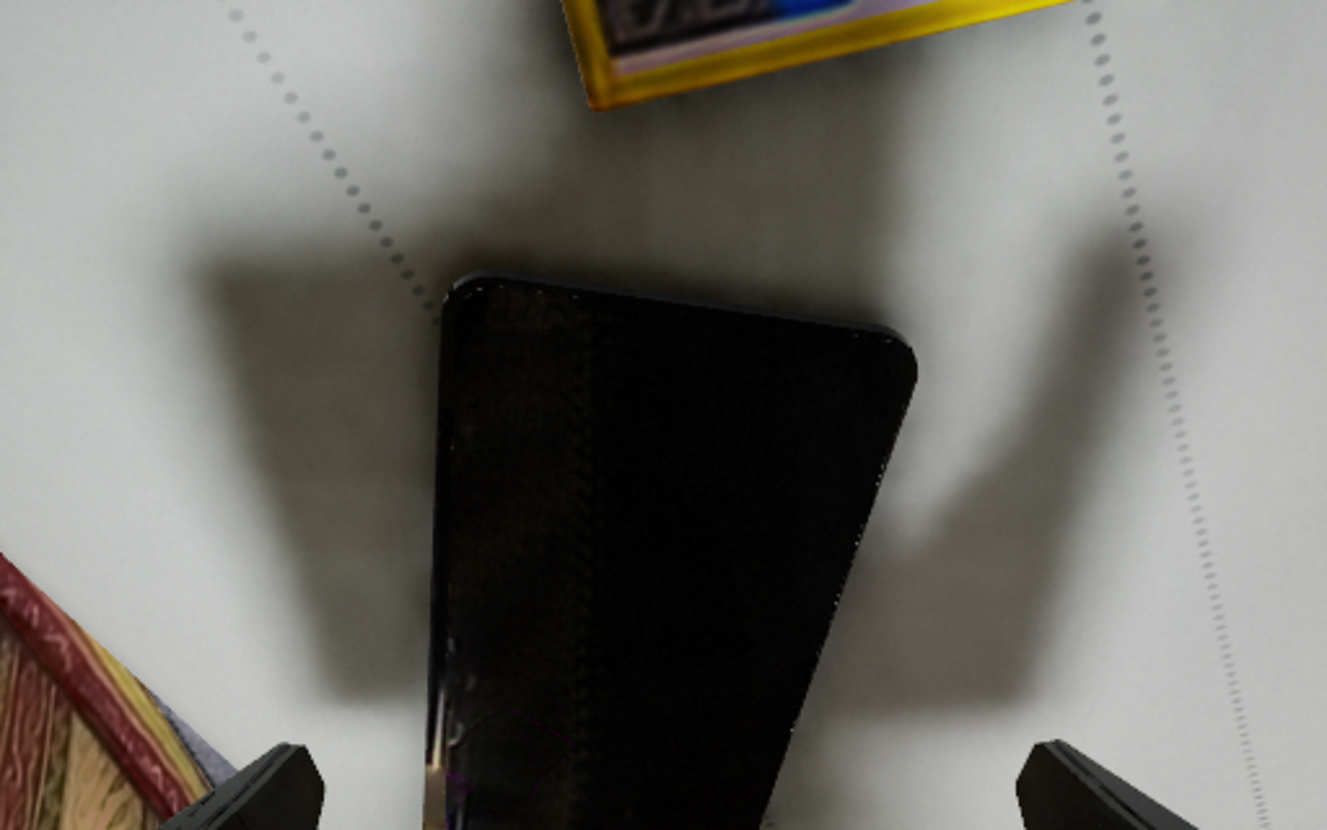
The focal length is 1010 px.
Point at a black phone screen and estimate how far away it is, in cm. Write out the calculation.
Pixel: (615, 499)
Endpoints: (433, 548), (852, 563)
Size in pixels = sqrt((852 - 433)^2 + (563 - 548)^2) = 419 px
True size: about 7.2 cm
Depth = focal length * true size / size in pixels = 1010 * 7.2 / 419 = 17.4 cm
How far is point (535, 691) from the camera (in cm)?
19.2
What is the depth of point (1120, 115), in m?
0.134
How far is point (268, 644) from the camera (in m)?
0.192
